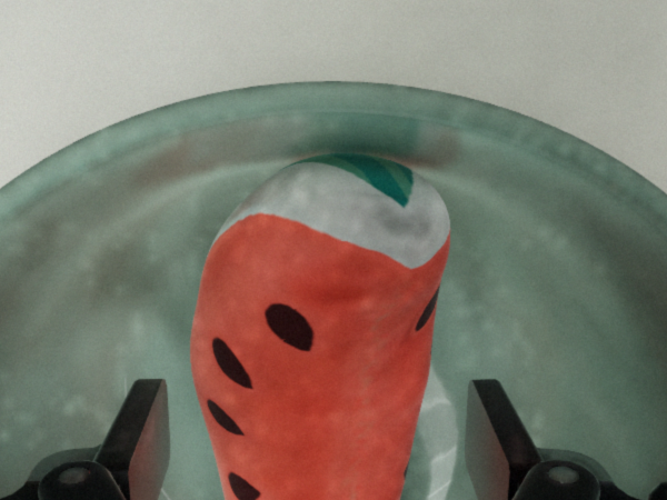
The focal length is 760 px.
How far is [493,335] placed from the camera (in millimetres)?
194

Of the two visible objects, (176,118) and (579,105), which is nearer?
(176,118)

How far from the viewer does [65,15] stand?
18.6 centimetres

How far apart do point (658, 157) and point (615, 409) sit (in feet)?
0.235

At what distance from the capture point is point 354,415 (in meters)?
0.149

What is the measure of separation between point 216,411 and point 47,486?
44 mm

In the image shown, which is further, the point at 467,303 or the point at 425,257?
the point at 467,303

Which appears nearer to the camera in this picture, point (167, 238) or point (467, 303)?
point (167, 238)

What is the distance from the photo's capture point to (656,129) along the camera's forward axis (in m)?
0.199

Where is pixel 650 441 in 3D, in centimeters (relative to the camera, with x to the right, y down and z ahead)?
(6.5, 4.0, 15.9)

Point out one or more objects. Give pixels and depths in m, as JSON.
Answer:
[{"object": "watermelon slice toy", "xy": [290, 417], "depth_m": 0.147}]

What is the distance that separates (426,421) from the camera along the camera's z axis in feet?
0.675

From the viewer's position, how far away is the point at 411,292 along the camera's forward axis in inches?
4.96

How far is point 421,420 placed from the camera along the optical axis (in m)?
0.206

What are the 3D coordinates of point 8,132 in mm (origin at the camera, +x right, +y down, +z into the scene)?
(-84, -30, 193)

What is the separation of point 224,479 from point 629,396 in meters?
0.093

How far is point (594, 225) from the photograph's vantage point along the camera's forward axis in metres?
0.129
